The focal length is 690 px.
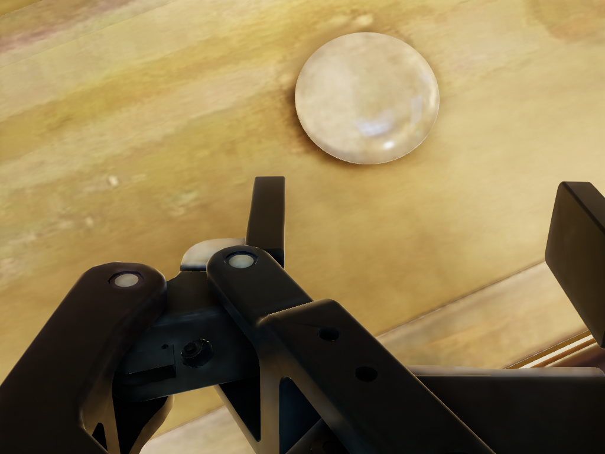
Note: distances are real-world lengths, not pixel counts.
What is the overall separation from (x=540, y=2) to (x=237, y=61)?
0.110m

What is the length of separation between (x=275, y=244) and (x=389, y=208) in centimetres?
10.3

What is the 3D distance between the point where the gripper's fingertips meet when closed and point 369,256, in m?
0.054

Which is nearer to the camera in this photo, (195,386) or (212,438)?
(195,386)

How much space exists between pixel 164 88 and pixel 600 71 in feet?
0.493

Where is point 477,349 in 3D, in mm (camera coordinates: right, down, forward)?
(55, 38, 218)

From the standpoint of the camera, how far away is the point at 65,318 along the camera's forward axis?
102 mm

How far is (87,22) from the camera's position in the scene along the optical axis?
0.249 metres

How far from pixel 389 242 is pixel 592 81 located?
0.091 m

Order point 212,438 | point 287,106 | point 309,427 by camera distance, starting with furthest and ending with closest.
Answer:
point 287,106 → point 212,438 → point 309,427

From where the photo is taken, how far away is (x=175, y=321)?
11.2 centimetres

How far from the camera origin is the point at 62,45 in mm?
243

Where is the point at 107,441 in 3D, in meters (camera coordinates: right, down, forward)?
(-0.027, 0.030, 0.097)

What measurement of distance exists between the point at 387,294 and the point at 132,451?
4.81 inches

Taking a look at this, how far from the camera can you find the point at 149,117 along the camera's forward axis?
236 mm

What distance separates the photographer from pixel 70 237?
0.224m

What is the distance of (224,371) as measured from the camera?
120 millimetres

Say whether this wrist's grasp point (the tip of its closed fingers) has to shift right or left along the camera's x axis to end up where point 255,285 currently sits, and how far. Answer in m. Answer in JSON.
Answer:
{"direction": "left", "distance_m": 0.035}

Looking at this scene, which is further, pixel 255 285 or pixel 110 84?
pixel 110 84

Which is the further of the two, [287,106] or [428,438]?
[287,106]

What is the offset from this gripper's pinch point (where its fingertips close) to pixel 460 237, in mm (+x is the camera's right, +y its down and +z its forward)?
(24, 8, 53)

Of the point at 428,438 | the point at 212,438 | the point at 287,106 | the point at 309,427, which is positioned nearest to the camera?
the point at 428,438

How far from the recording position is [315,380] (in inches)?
3.37

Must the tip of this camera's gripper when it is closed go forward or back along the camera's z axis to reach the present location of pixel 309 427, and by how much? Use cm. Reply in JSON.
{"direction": "back", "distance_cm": 6.6}

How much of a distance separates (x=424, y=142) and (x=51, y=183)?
0.125 meters

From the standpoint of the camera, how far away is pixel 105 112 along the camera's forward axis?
0.236 meters

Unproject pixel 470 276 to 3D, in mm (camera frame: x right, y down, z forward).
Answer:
(53, 16, 219)
